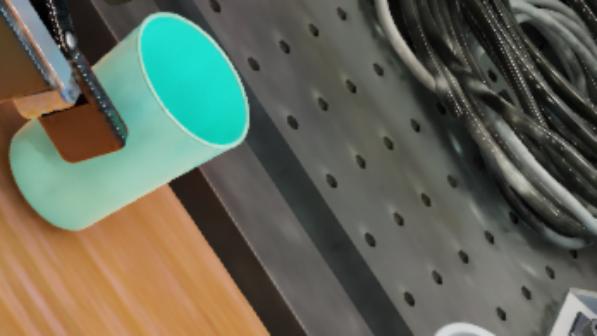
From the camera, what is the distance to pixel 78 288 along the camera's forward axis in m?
1.081

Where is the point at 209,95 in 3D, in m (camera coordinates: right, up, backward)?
(-0.029, 0.023, -1.087)

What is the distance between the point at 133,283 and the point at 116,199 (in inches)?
1.64

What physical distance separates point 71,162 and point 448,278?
0.243 metres

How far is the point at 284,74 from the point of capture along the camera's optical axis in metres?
1.230

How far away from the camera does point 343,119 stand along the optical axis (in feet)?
4.084

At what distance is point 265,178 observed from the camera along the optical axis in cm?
120.9

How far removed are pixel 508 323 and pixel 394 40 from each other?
118 mm

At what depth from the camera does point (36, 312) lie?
3.472ft

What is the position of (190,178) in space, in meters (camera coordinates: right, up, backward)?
(-0.038, -0.004, -1.183)

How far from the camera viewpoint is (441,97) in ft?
4.242

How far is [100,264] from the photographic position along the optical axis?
1096 mm

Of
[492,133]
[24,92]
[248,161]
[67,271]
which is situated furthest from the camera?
[492,133]

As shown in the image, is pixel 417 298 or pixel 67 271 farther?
pixel 417 298

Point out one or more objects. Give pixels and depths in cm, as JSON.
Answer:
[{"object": "coiled cable", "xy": [580, 40], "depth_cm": 138.3}]

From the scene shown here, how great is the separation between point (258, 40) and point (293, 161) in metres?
0.050

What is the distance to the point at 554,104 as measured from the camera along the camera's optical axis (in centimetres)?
128.3
